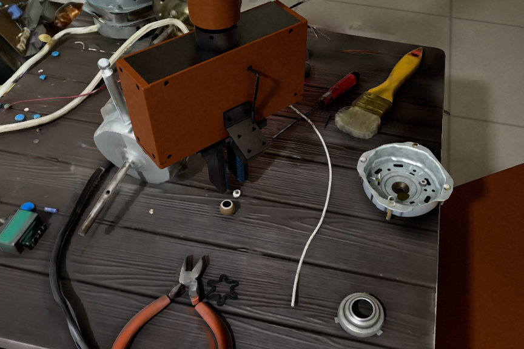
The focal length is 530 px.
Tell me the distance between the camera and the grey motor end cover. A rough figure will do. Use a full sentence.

From the viewpoint of this photo, the grey motor end cover is 58 cm away.

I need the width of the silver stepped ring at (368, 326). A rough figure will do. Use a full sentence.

The silver stepped ring at (368, 326) has a width of 4 cm.

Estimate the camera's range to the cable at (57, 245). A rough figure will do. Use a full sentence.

From the viewpoint of this photo, the cable at (57, 245) is 50 cm away.

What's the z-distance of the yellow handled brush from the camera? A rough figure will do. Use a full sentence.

The camera sees the yellow handled brush at a depth of 63 cm.

